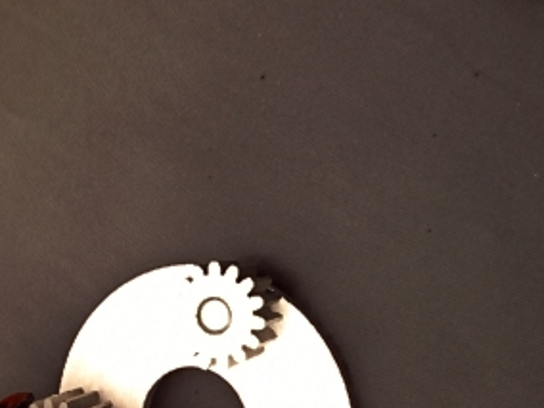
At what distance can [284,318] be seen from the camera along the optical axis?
11.68 inches

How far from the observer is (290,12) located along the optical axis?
31.2 cm

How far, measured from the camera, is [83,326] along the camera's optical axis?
1.094 ft

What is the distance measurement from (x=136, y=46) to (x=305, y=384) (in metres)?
0.173

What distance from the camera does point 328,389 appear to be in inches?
11.41

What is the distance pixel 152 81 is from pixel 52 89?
5.6 cm

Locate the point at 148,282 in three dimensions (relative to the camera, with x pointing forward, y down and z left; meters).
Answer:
(0.316, 0.035, 0.056)

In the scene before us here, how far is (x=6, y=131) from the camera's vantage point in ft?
1.158

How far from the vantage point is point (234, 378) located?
0.990 ft

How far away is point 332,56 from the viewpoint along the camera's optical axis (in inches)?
12.02

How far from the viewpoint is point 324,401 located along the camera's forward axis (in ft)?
0.952

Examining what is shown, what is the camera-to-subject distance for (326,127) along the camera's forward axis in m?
0.304

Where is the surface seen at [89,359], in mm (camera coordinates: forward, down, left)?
(322, 71, 84)

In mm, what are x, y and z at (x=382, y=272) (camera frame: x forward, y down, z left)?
(294, 28, -44)

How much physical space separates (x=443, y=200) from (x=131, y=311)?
0.473ft
